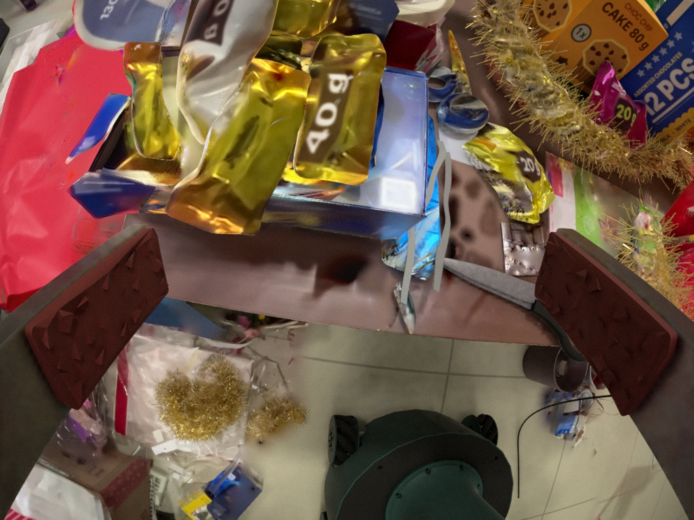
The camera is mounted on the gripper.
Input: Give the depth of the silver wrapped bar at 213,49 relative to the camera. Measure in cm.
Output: The depth of the silver wrapped bar at 213,49 is 11 cm.
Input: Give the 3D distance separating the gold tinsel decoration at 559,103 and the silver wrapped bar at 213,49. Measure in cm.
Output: Taking depth into account, the gold tinsel decoration at 559,103 and the silver wrapped bar at 213,49 are 23 cm apart.
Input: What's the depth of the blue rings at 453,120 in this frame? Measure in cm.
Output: In camera coordinates, the blue rings at 453,120 has a depth of 24 cm.
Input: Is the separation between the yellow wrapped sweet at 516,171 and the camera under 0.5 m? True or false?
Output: True
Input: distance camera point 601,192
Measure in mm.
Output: The estimated depth of point 601,192 from the camera is 270 mm.
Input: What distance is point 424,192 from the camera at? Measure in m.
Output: The camera sees point 424,192 at a depth of 0.17 m.
